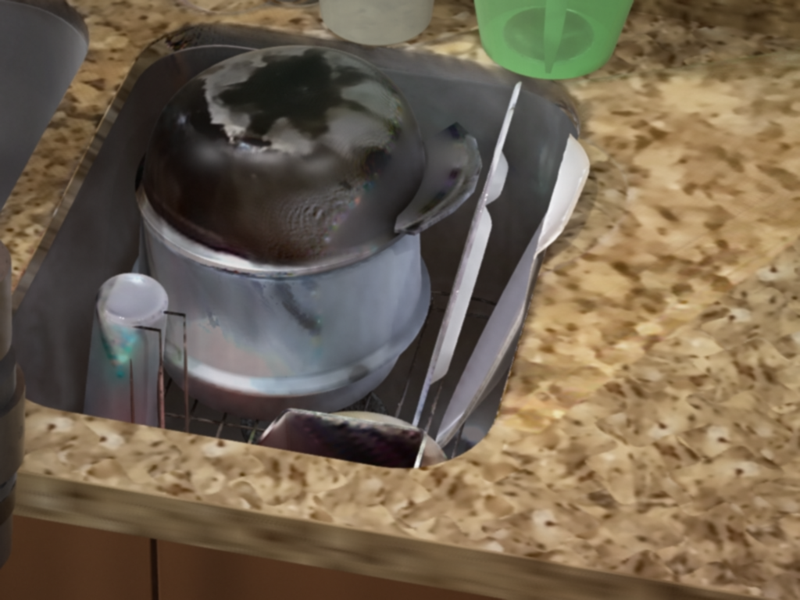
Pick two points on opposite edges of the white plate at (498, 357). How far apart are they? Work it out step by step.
Actual size ≈ 21.7 cm
Opposite edges: (461, 425), (584, 150)
Size in pixels = √((584 − 461)² + (425 − 150)²) = 301 px
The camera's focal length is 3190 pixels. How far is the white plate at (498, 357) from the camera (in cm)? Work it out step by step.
Distance = focal length × actual size / size in pixels = 3190 × 21.7 / 301 = 230.0 cm
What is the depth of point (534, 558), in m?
2.013
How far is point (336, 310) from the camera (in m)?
2.344
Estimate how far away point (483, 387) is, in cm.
224.3
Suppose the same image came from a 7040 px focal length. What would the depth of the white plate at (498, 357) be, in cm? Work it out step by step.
Distance = focal length × actual size / size in pixels = 7040 × 21.7 / 301 = 507.5 cm
